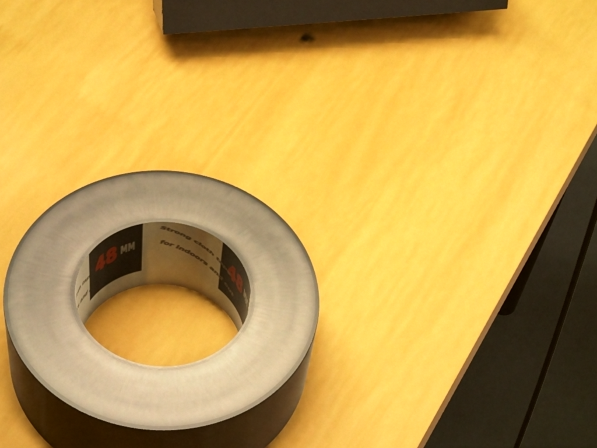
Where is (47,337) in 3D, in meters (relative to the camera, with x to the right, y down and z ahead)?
(-0.097, 0.044, 0.538)

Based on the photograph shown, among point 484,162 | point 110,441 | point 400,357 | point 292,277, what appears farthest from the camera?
point 484,162

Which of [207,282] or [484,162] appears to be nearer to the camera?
[207,282]

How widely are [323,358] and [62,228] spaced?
125 millimetres

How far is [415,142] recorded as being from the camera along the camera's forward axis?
0.680 meters

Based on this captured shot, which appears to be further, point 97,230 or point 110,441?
point 97,230

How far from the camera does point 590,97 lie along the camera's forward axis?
28.03 inches

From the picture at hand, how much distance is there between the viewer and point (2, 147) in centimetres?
65.1

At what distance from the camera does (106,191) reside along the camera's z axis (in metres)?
0.584

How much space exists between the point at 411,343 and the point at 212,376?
111 mm

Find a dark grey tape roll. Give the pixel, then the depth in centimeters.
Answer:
[137,237], 58.2 centimeters

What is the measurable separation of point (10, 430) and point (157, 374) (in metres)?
0.074

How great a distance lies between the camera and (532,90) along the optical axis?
0.710m

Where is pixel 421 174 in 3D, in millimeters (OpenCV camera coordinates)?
(59, -24, 668)

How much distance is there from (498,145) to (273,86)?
115mm

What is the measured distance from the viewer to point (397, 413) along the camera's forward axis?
58.6 cm

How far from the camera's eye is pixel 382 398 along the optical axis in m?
0.590

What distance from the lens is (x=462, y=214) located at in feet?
2.151
